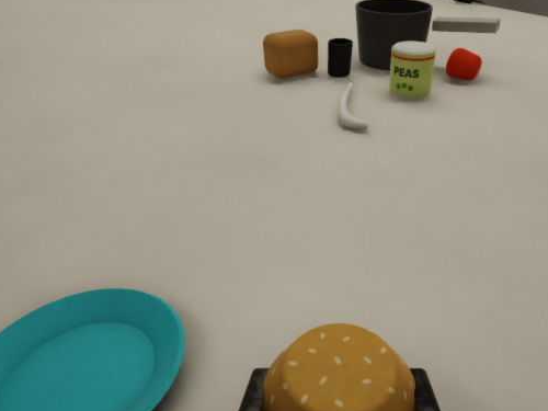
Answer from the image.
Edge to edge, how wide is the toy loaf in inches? 2.5 inches
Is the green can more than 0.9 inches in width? yep
